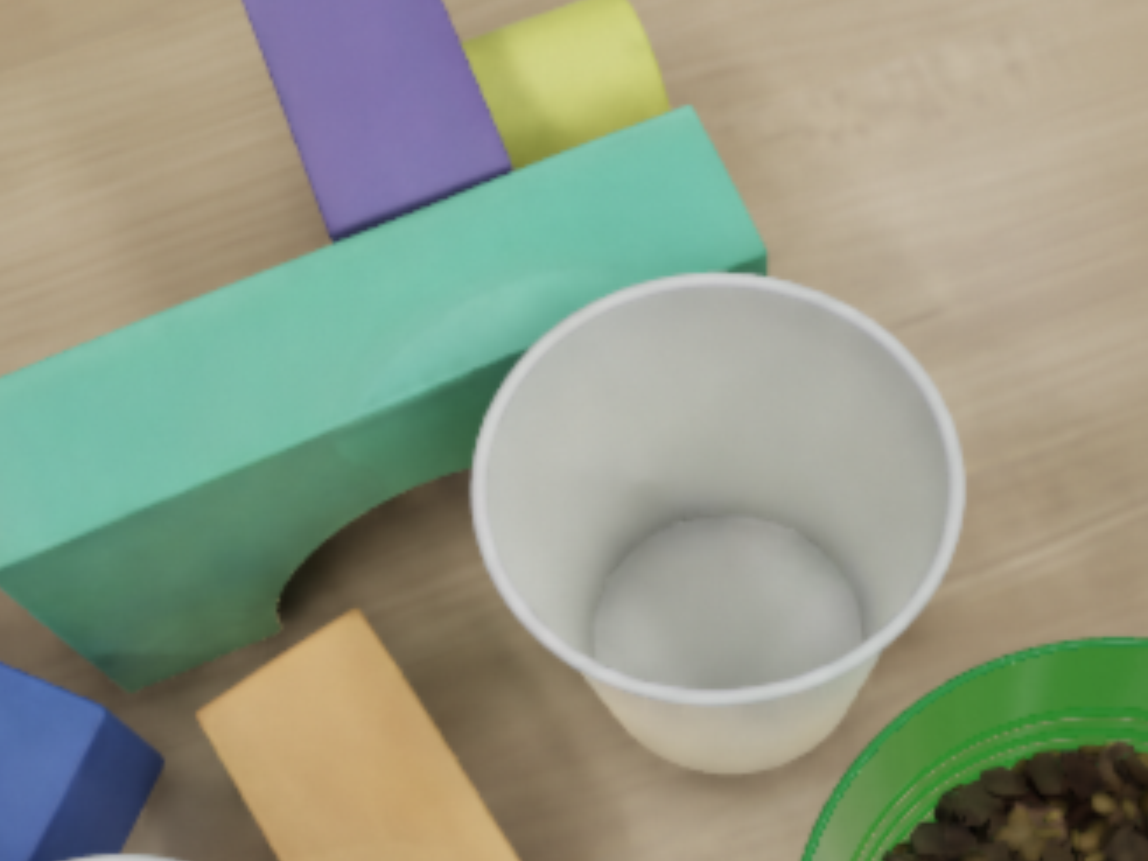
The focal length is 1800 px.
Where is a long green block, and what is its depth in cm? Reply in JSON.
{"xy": [222, 393], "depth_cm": 32.4}
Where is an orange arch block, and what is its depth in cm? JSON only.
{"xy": [323, 792], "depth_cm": 33.4}
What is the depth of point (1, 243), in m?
0.431
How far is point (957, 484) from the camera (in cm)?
29.0
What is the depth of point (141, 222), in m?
0.430
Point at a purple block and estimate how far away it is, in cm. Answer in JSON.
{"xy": [414, 127], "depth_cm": 34.1}
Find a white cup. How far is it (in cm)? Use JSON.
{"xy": [757, 418], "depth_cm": 34.4}
